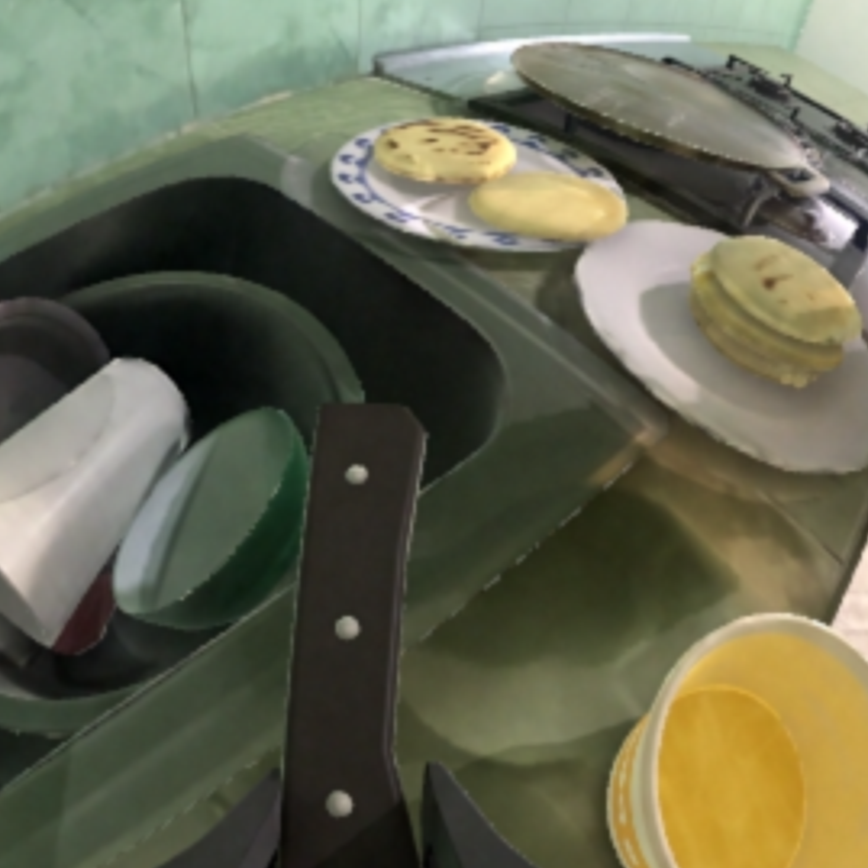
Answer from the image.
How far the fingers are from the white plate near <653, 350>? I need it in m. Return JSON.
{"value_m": 0.279}
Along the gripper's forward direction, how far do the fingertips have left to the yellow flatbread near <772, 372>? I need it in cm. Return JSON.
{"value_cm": 22.1}
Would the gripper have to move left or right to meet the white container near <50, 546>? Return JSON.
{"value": "left"}
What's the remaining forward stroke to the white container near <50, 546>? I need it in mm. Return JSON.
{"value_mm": 197}
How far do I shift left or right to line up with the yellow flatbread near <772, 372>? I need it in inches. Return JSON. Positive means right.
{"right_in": 8.9}
